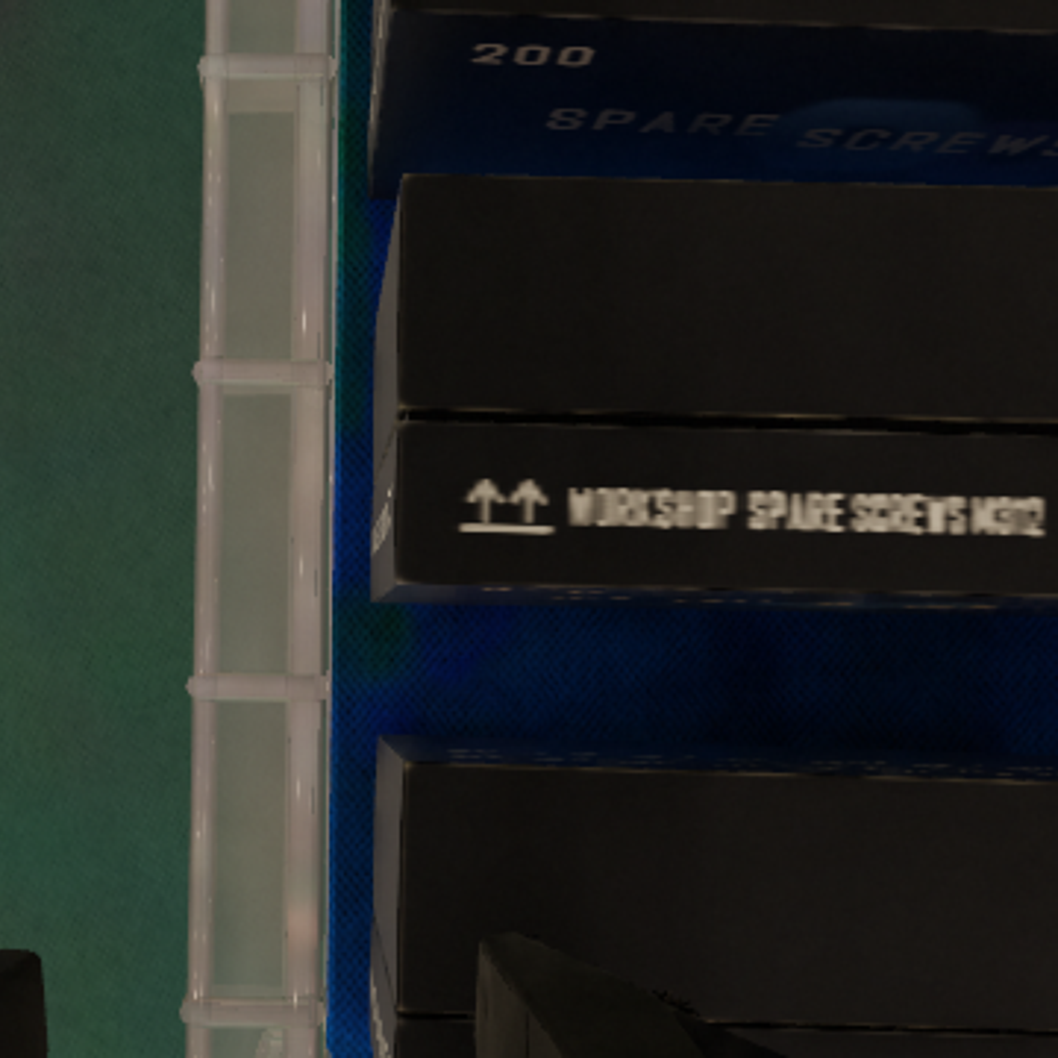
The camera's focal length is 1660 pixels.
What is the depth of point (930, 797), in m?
0.204
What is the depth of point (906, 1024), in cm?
20.2
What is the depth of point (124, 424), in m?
0.322
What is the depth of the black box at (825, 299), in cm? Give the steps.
Actual size ≈ 3.1 cm
Edge pixels: (825, 182), (825, 429)
Apparent size = 429 - 182 = 247 px
Depth = focal length · actual size / apparent size = 1660 · 3.1 / 247 = 20.8 cm
